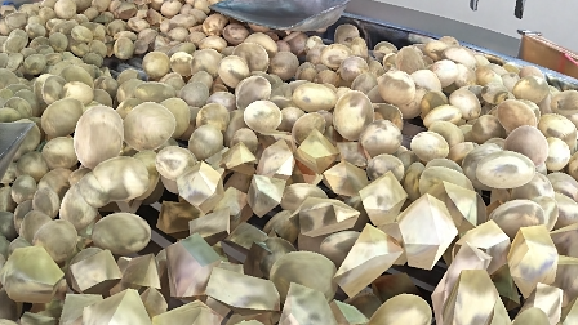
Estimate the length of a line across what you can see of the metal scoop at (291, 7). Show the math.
Actual span ≈ 24.2 cm
Edges: (207, 7), (345, 7)
Apparent span = 345 − 207 = 138 px
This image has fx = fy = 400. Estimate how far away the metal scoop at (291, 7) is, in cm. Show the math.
Depth = focal length × actual span / apparent span = 400 × 24.2 / 138 = 70.1 cm
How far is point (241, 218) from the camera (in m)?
0.337
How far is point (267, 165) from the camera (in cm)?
34.9
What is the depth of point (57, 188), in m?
0.360
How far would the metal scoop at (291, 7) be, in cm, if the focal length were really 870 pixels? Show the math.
Depth = focal length × actual span / apparent span = 870 × 24.2 / 138 = 152.6 cm
